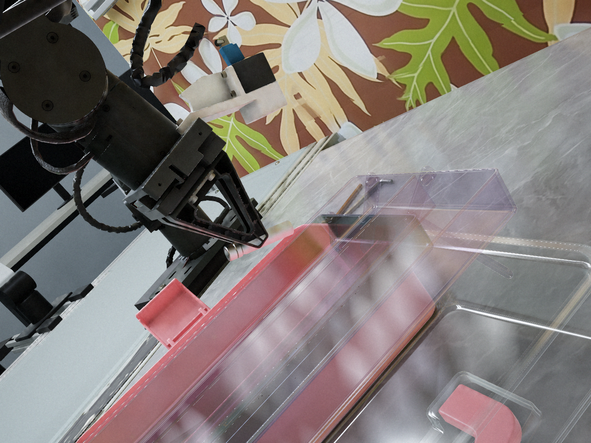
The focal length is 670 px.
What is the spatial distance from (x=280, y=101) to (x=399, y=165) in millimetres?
283

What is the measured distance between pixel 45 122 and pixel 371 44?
65.3 centimetres

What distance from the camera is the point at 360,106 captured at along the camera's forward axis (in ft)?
3.407

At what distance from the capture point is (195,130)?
457mm

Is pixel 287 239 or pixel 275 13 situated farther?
pixel 275 13

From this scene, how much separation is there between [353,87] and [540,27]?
0.954 ft

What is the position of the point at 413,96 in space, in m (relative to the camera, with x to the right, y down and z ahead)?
(0.170, -0.181, 0.979)

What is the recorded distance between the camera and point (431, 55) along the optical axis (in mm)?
920

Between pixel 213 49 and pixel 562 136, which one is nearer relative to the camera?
pixel 562 136

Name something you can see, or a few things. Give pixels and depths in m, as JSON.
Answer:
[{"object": "metal cylinder", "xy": [278, 232], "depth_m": 0.522}]

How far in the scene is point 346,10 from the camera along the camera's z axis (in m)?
0.938

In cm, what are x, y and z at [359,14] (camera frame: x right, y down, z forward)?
(8.9, -28.6, 93.1)

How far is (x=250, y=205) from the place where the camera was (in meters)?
0.509

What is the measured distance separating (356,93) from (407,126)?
182 mm

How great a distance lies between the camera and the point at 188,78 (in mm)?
1186

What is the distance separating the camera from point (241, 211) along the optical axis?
20.24 inches

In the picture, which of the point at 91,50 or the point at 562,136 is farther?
the point at 562,136

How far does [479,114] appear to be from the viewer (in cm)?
73.7
